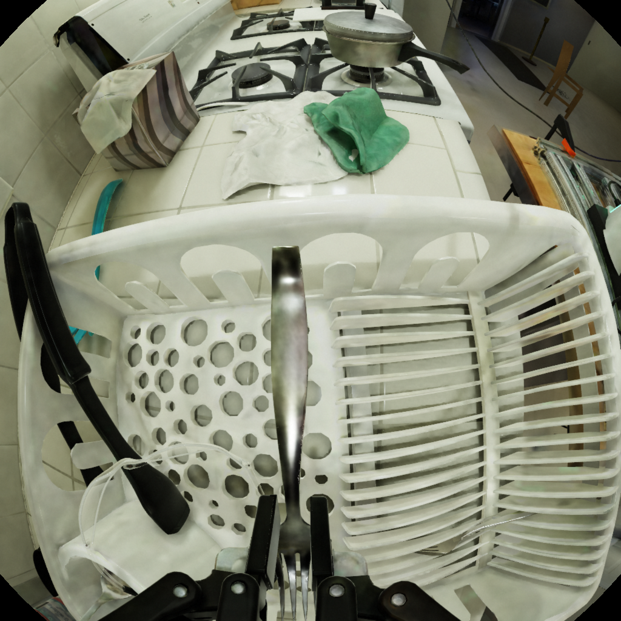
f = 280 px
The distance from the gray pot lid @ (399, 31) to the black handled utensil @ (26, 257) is 0.553 metres.
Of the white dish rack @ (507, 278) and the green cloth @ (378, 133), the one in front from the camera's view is the white dish rack.
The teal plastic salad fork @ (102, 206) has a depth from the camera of 0.279 metres.
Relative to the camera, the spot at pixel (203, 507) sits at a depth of 0.187 metres.
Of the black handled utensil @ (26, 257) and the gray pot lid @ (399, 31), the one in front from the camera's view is the black handled utensil.
